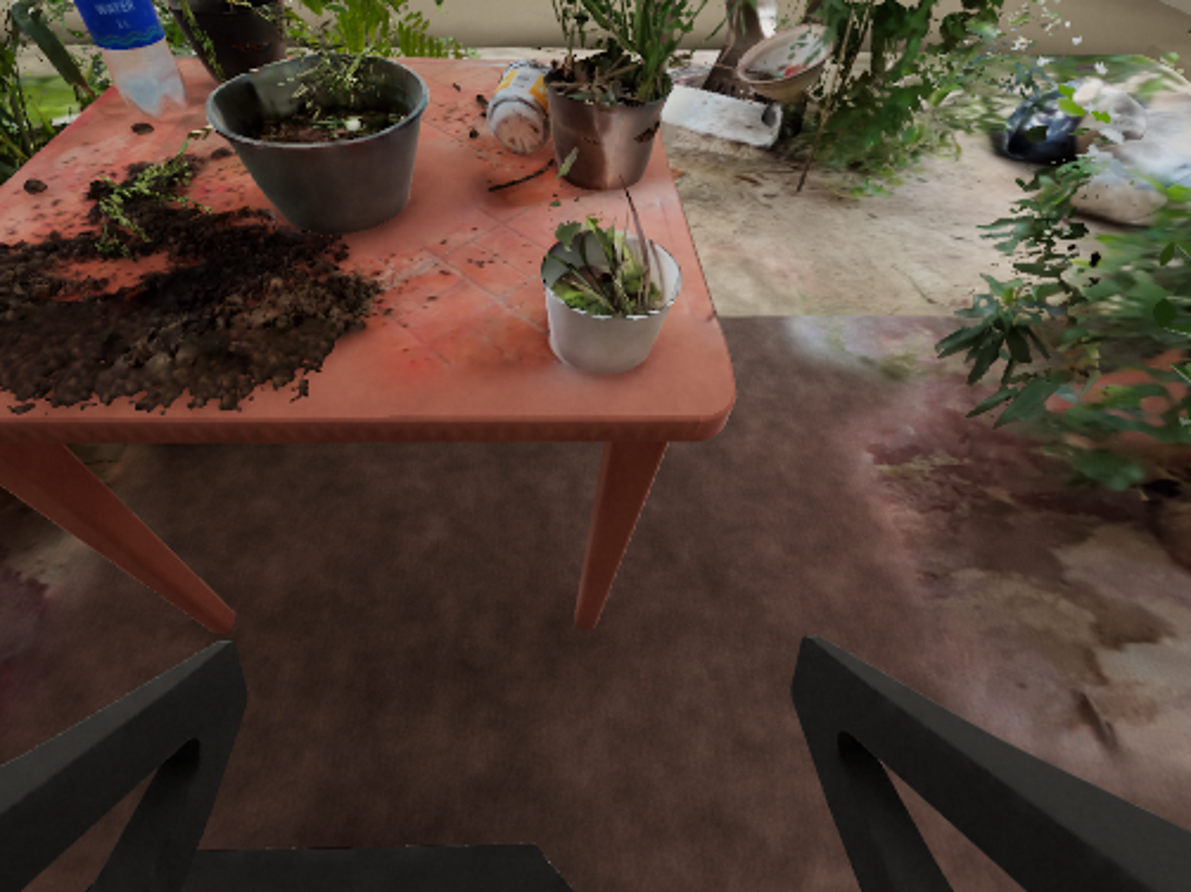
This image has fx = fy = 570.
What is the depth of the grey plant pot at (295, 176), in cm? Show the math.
True span ≈ 21.0 cm
Edges: (206, 106), (417, 141)
Span in pixels = √((417 - 206)² + (141 - 106)²) = 214 px
Distance from the camera = focal length · true span / span in pixels = 570 · 21.0 / 214 = 55.9 cm
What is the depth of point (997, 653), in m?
1.054
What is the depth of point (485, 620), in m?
1.086
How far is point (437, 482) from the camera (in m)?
1.275
